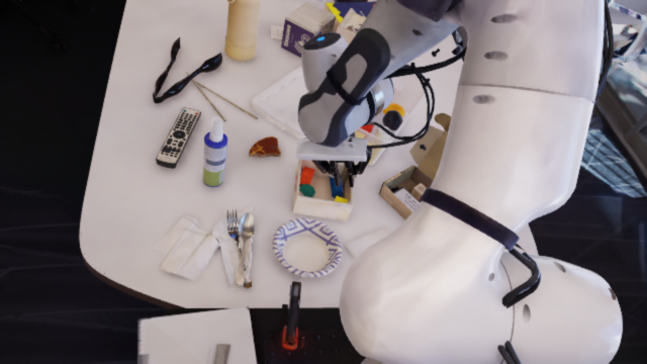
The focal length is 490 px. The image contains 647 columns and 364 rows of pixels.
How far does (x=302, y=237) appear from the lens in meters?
1.117

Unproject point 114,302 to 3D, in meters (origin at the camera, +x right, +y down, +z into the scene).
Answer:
(-0.717, 0.415, 1.698)

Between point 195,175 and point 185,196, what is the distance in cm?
6.9

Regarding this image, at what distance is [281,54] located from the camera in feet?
5.161

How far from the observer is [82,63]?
2.459m

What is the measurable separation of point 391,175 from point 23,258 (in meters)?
1.331

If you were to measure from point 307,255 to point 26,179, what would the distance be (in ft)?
4.701

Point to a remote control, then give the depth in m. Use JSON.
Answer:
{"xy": [184, 130], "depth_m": 1.232}

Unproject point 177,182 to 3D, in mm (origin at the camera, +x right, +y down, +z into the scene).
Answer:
(-339, 1, 1148)

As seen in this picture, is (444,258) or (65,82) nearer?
(444,258)

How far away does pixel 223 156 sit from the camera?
43.08 inches

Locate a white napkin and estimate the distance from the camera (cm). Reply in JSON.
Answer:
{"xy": [186, 254], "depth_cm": 102.2}

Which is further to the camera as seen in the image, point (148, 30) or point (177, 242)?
point (148, 30)

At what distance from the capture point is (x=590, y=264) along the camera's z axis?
229.6cm

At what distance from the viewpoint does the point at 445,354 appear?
1.288 feet

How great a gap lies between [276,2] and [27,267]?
1274 millimetres

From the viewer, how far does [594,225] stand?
2476 mm

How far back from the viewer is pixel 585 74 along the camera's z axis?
14.80 inches

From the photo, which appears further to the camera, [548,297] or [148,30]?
[148,30]
